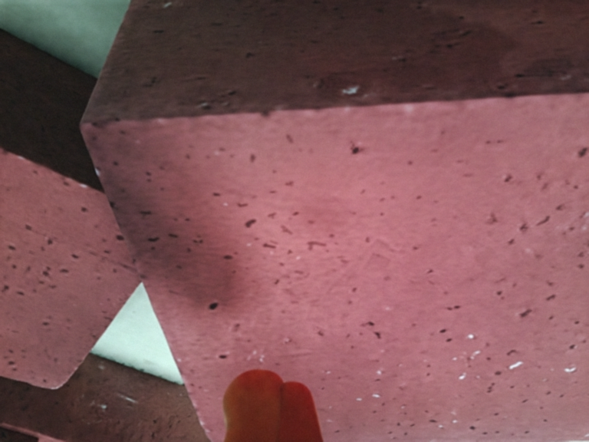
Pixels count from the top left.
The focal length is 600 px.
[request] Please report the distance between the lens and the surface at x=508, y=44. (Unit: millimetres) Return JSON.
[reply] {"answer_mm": 101}
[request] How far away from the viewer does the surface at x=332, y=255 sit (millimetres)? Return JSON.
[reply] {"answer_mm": 116}
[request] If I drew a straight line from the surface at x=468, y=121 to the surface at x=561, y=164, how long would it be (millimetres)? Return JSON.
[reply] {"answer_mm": 19}
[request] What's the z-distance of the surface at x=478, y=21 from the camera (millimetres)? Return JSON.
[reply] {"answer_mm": 108}
